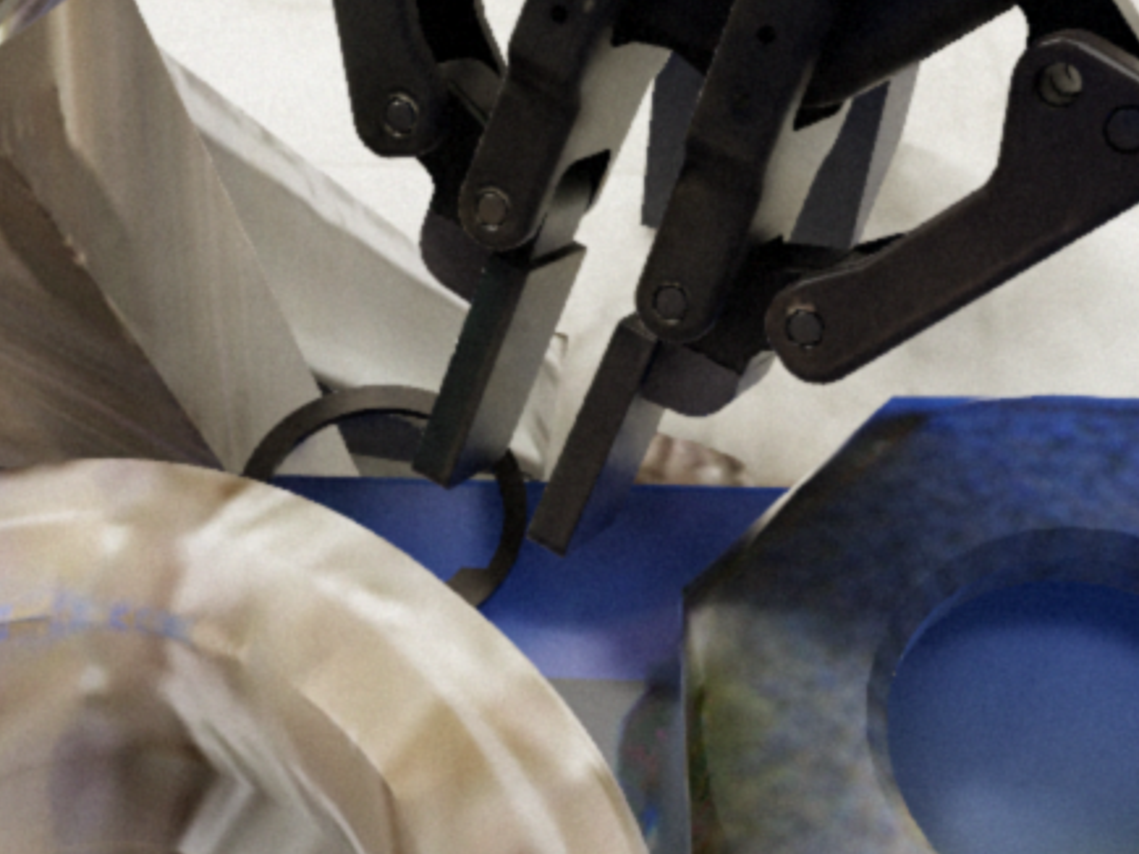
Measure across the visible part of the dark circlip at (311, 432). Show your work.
Real size: about 3.0 cm
Edges: (248, 459), (422, 387)
Size in pixels = sqrt((422 - 248)^2 + (459 - 387)^2) = 188 px
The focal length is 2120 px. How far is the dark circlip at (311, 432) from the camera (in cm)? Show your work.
Depth = focal length * real size / size in pixels = 2120 * 3.0 / 188 = 33.8 cm
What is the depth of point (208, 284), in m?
0.313
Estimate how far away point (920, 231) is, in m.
0.269
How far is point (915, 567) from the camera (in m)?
0.309
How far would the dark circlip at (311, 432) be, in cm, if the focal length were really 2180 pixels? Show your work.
Depth = focal length * real size / size in pixels = 2180 * 3.0 / 188 = 34.8 cm
